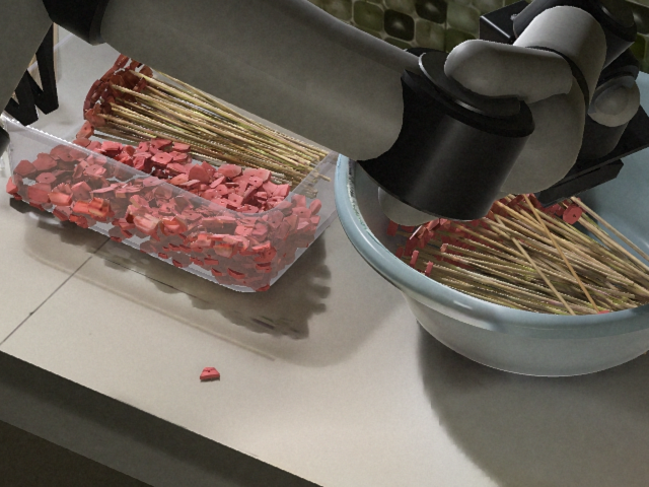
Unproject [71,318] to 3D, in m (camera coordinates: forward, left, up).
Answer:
(2.134, 0.196, -0.058)

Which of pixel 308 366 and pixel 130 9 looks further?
pixel 308 366

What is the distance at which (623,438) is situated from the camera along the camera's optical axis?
6.694 feet

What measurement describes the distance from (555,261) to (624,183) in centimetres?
10.9

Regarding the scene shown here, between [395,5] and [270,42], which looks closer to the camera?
[270,42]

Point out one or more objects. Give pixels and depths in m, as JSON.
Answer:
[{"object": "thin tan stick", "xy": [623, 251], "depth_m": 2.167}]

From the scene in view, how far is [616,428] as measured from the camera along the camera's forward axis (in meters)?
2.049

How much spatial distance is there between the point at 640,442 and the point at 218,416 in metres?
0.314

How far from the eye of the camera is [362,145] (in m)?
1.515

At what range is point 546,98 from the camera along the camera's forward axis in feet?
5.155

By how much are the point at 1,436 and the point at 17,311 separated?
0.530 metres

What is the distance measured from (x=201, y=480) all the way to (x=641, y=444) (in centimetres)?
32.9

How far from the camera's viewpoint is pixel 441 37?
2393 mm

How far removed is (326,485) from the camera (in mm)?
1994

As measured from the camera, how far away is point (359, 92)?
150.2 centimetres

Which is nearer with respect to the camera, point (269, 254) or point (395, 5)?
point (269, 254)

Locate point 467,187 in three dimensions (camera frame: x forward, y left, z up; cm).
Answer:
(151.5, -7.9, 3.1)

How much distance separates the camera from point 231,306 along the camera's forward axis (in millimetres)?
2149
